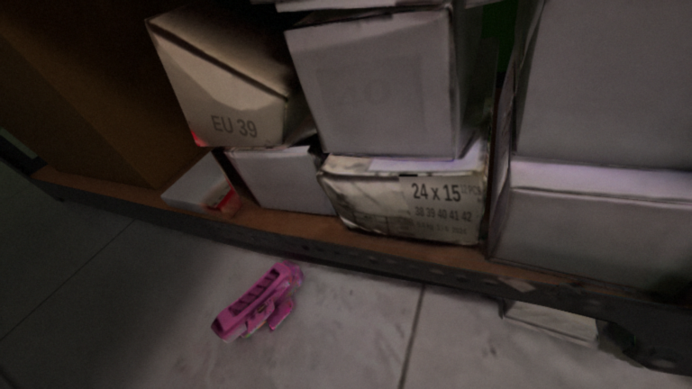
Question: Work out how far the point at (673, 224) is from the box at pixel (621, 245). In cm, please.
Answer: around 2.5 cm

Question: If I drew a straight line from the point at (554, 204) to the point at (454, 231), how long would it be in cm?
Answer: around 7.3 cm

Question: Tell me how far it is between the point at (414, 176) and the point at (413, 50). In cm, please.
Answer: around 7.8 cm

